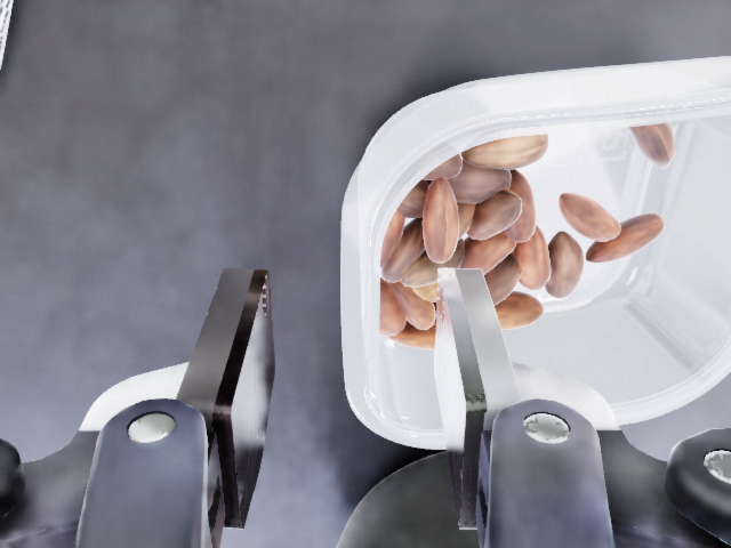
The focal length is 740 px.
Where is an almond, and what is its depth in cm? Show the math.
Position in the image: (652, 225)
Edge pixels: (586, 258), (663, 219)
Apparent size = sqrt((663 - 586)**2 + (258 - 219)**2) = 86 px
Real size ~ 1.9 cm
Depth = focal length * real size / apparent size = 740 * 1.9 / 86 = 16.3 cm
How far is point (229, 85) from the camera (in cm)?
14.0
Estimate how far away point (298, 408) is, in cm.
19.9
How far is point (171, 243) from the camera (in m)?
0.16
